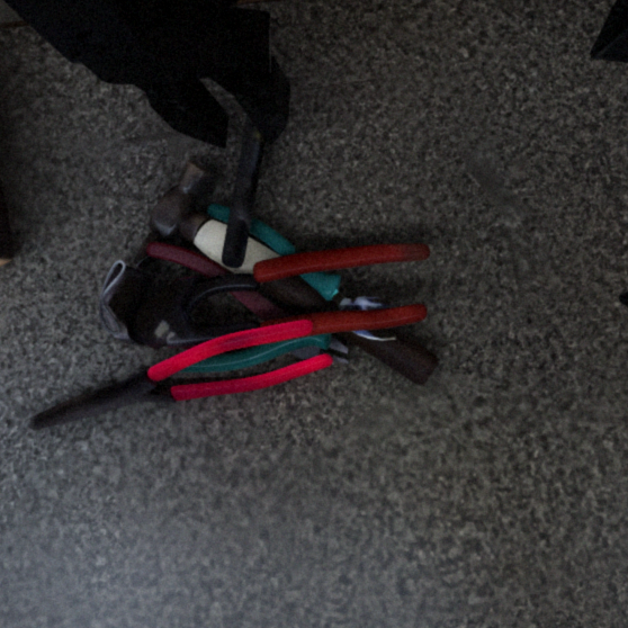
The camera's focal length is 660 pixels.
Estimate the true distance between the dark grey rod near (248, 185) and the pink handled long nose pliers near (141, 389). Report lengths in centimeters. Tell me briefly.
About 16.0 cm.
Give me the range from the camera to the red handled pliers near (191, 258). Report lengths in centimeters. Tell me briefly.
Approximately 46.2 cm.
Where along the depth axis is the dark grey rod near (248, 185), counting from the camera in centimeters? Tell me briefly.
46.6 cm or so.
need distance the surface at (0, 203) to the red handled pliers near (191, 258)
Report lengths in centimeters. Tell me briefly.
Best guess: 16.1 cm.
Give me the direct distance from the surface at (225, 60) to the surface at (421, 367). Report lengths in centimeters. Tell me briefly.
I'd say 23.1 cm.
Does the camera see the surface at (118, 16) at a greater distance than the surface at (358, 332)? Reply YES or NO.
NO
